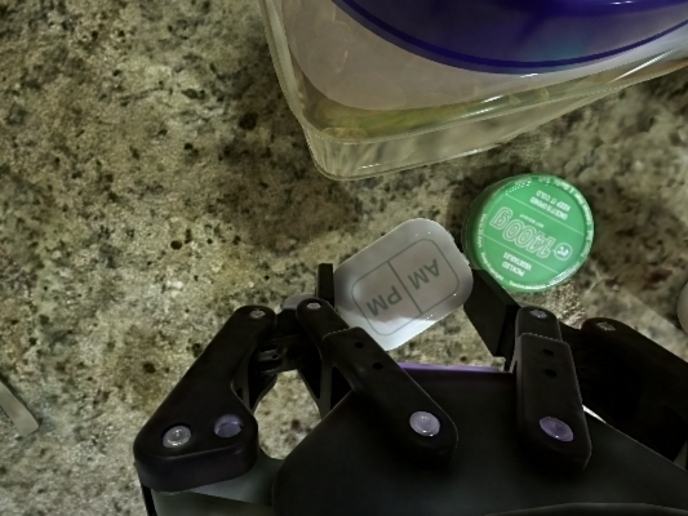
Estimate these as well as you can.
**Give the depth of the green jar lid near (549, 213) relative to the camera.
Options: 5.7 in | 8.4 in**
8.4 in

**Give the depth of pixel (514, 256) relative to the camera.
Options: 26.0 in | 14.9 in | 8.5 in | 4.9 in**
8.5 in

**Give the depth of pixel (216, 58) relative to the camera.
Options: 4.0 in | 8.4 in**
8.4 in

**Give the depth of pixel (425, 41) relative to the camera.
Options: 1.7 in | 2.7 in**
2.7 in

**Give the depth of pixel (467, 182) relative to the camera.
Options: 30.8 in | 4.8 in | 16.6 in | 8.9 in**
8.9 in

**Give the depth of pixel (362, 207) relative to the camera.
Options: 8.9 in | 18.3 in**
8.9 in

